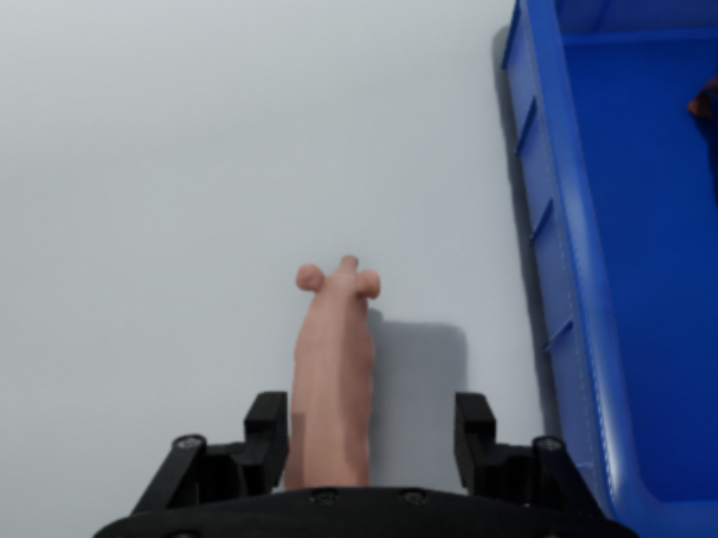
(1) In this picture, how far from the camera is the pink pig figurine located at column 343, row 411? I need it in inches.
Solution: 7.9 in
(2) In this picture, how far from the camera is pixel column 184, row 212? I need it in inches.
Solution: 11.1 in
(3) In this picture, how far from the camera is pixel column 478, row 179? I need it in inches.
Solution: 11.1 in
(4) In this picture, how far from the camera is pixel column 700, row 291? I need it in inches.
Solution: 10.0 in
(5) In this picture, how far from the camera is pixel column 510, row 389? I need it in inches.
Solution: 9.7 in
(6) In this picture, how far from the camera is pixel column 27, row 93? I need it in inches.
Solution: 12.2 in
